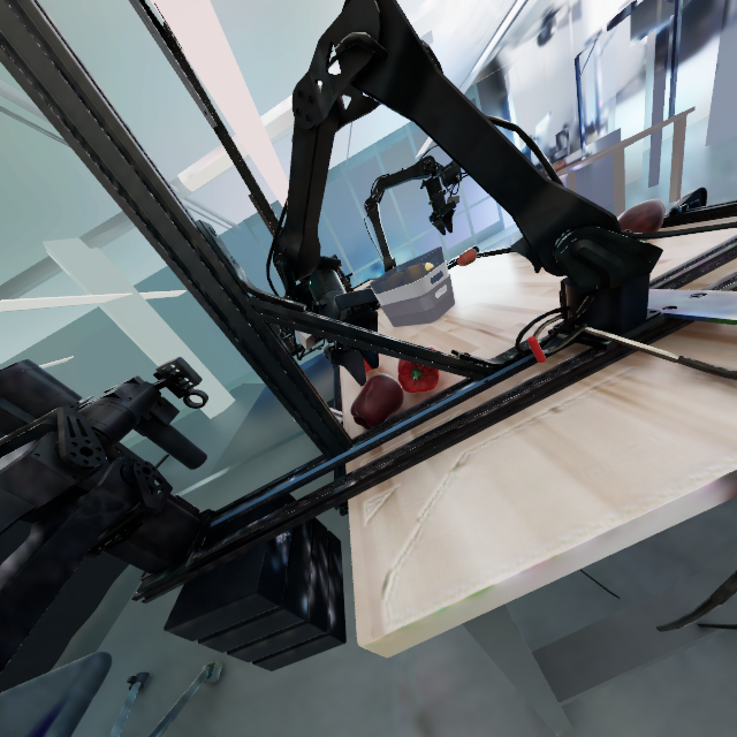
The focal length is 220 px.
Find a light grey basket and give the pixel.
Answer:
[395,295]

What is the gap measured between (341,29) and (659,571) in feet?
4.103

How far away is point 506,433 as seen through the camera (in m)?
0.229

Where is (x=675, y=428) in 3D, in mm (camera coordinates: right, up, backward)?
(236, -47, -168)

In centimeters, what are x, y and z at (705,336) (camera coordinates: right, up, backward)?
(33.2, 3.1, -21.5)

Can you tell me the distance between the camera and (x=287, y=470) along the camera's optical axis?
5.768 ft

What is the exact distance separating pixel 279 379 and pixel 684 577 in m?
1.127

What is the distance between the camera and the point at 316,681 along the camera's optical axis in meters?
0.731

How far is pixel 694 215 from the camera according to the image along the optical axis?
389 mm

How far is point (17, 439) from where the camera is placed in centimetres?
22.0

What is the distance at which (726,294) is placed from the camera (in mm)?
215

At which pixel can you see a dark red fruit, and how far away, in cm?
(378, 397), 30.6 cm

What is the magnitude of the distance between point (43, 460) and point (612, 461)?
492 millimetres

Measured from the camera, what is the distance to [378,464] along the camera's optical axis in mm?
254

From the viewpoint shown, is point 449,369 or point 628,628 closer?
point 449,369

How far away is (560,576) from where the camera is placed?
15.7cm

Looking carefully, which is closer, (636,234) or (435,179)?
(636,234)

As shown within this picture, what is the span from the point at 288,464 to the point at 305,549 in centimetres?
170.3

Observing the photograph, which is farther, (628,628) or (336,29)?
(628,628)
